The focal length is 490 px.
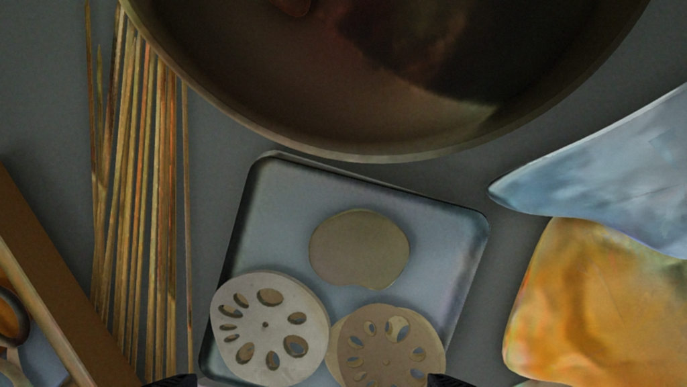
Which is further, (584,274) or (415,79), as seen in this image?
(584,274)

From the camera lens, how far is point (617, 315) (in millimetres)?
330

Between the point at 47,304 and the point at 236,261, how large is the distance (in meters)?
0.125

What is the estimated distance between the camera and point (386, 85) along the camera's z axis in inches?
11.26

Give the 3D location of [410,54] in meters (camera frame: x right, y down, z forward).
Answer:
(0.038, -0.079, 0.284)

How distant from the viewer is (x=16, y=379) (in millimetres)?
323

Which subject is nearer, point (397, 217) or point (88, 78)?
point (397, 217)

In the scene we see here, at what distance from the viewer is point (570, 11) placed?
0.919 ft

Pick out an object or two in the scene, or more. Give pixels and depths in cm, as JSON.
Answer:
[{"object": "scissors", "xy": [14, 370], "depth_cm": 32.3}]

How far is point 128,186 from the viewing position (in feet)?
1.119

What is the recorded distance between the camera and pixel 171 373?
0.363 m

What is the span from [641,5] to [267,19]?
19.2 cm

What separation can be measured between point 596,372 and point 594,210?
0.117 m

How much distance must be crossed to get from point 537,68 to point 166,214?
259 millimetres

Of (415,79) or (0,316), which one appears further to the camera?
(0,316)

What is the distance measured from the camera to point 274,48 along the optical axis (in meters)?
0.284

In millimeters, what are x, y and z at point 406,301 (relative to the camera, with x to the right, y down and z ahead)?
(40, 69, 316)

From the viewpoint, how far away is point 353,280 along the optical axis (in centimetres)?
30.5
